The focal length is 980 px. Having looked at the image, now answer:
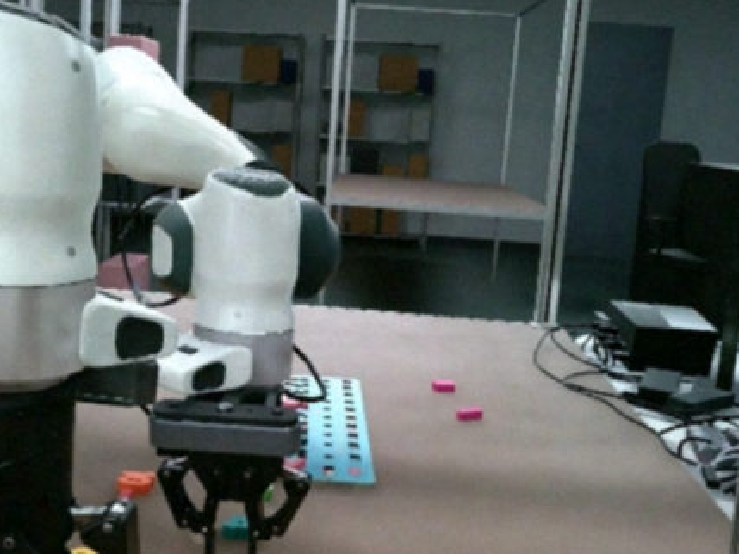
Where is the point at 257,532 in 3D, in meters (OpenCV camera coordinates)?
(-0.099, 0.227, 0.871)

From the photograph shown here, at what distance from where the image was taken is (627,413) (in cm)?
154.1

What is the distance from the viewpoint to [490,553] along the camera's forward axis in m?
1.00

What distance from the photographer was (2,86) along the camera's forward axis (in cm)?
43.1

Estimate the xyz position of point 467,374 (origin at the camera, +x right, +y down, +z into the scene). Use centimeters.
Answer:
(16.8, 16.7, 169.9)

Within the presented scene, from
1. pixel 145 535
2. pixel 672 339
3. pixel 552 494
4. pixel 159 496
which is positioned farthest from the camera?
pixel 672 339

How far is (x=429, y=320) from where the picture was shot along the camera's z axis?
2121mm

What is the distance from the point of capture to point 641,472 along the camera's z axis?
128.1 centimetres

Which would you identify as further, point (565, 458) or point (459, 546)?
point (565, 458)

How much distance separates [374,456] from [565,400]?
457 millimetres

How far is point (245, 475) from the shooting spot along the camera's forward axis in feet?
2.82

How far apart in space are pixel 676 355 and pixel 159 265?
1224mm

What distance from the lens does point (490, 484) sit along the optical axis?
1191 mm

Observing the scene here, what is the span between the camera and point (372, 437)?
1323 mm

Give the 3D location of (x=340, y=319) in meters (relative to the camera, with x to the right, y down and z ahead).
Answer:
(-0.062, 0.088, 2.064)

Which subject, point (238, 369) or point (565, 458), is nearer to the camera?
point (238, 369)

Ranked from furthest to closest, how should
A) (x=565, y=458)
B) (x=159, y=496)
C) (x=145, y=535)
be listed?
(x=565, y=458), (x=159, y=496), (x=145, y=535)

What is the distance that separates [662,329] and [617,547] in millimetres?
852

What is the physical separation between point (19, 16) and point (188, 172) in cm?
61.6

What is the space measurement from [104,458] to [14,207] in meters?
0.78

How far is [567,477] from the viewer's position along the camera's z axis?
1.24 meters

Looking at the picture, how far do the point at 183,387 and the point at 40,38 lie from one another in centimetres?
39.6

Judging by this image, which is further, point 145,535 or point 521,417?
point 521,417
